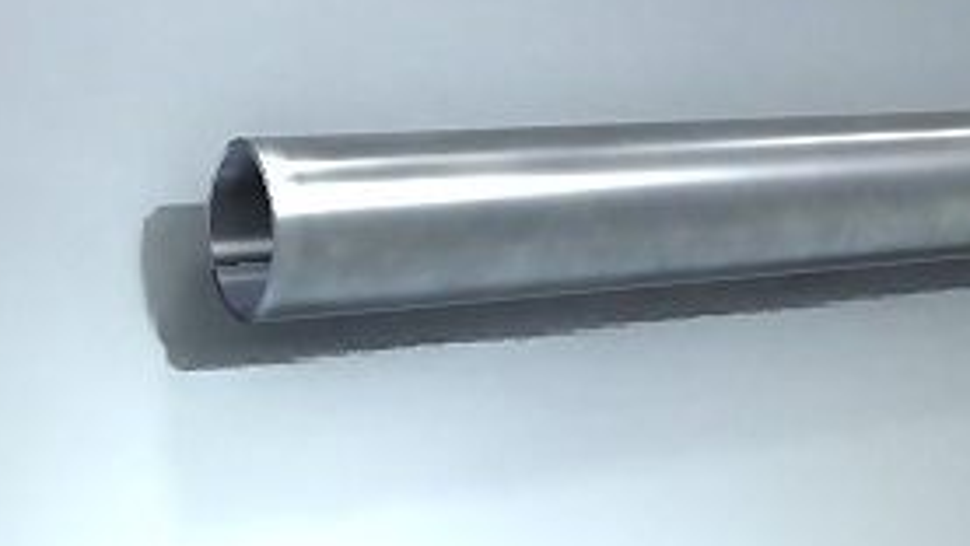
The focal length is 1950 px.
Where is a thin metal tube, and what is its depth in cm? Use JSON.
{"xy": [372, 253], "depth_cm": 21.2}
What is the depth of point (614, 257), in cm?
22.9
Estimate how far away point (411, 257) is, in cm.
21.4
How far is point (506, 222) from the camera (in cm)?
22.0
